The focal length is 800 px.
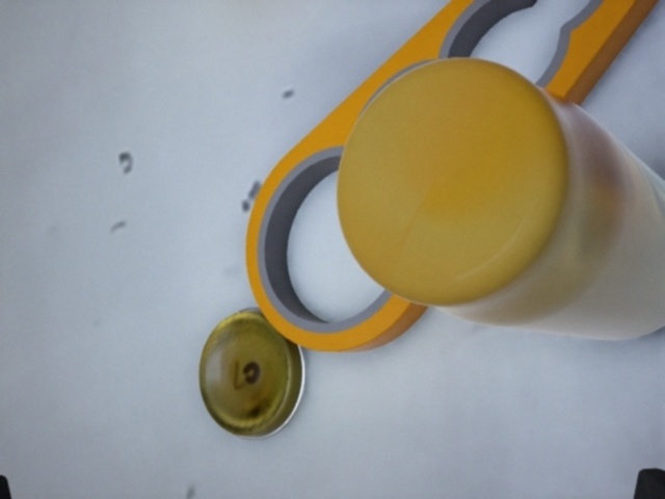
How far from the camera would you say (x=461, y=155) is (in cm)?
15.8

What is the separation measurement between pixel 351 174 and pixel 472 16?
0.509ft

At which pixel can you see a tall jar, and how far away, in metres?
[460, 148], 0.159 metres

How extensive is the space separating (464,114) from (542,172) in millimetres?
21

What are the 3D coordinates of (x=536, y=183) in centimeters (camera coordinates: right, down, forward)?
(3.8, -1.2, 14.9)

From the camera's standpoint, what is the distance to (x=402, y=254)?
0.163 metres

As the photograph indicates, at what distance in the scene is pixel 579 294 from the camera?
175mm

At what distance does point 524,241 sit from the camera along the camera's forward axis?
14.9 cm

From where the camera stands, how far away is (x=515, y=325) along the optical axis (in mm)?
185

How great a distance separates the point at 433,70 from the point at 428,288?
4.5cm

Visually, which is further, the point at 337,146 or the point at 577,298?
the point at 337,146

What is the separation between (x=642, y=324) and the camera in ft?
0.777

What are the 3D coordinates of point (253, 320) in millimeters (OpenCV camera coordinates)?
(-35, 31, 352)

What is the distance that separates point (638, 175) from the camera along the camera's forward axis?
18.9 cm

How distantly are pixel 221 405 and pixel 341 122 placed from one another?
5.37 inches

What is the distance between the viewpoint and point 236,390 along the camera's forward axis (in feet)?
1.166

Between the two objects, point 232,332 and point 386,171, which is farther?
point 232,332

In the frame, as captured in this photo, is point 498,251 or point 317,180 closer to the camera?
point 498,251
